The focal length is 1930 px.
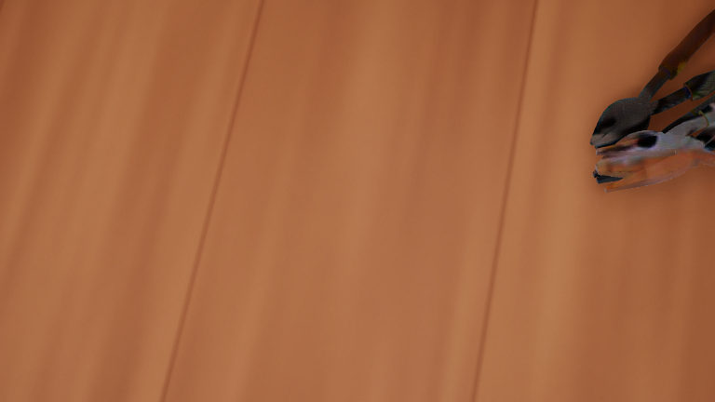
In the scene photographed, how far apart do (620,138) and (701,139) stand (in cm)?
5.8

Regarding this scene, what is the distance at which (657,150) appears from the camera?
1.227 meters

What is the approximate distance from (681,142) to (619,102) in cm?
6.4

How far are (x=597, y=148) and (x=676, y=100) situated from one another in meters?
0.063

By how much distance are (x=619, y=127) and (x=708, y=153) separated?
0.068 m

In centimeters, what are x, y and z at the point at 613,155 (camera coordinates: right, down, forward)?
(16.5, -2.9, 124.2)

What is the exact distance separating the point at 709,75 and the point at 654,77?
1.44 inches

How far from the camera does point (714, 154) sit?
122.6cm

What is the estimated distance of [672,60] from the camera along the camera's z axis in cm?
128.5

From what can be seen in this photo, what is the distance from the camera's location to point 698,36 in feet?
4.246

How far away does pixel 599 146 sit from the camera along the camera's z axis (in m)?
1.263

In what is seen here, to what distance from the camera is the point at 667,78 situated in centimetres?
128.5

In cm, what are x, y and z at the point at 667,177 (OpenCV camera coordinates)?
(19.7, -1.5, 122.5)

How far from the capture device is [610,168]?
123.9 centimetres

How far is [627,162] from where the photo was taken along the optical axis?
1.239 meters

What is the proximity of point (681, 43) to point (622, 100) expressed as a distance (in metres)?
0.060

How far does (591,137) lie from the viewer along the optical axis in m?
1.267

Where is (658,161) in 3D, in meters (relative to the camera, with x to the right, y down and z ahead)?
(0.193, -0.025, 1.235)
